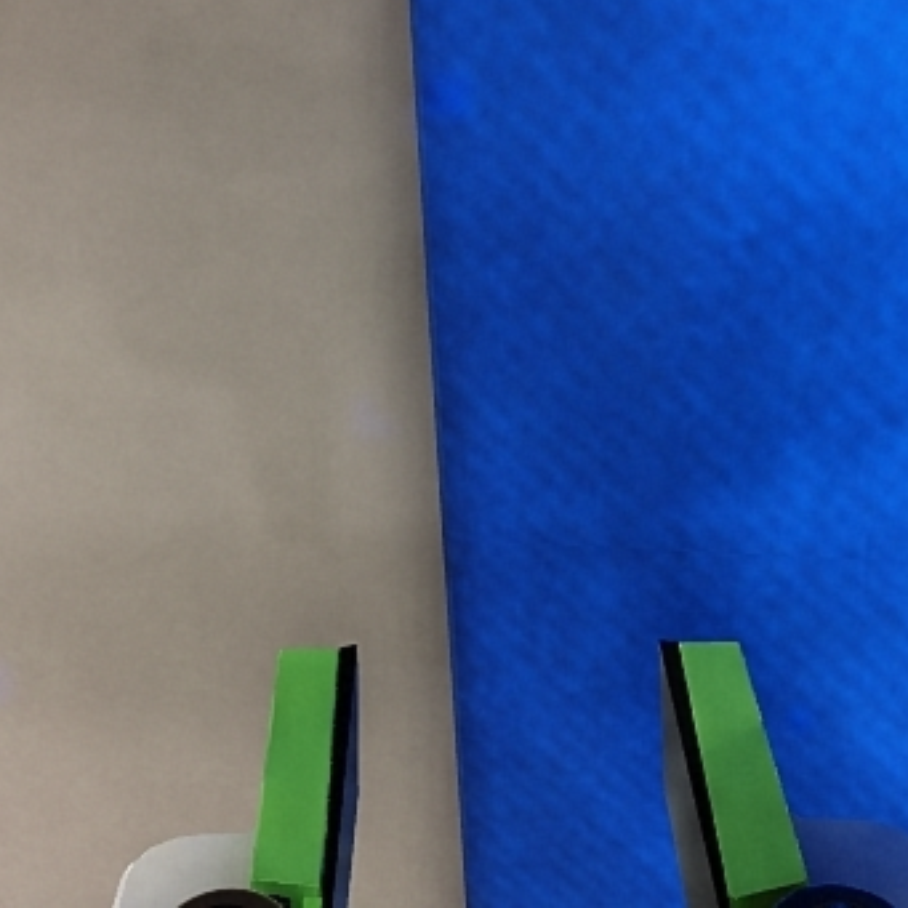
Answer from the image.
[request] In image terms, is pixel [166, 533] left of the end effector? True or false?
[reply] true
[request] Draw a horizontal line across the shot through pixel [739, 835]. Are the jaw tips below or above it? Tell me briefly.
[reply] In the shot, the jaw tips are above pixel [739, 835].
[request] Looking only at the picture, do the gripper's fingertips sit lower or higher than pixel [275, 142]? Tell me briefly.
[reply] The gripper's fingertips are lower in the picture.
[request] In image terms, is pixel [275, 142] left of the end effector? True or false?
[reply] true
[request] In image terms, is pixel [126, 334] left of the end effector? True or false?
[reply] true
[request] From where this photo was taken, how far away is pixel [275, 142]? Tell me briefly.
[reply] 16.6 cm, roughly.
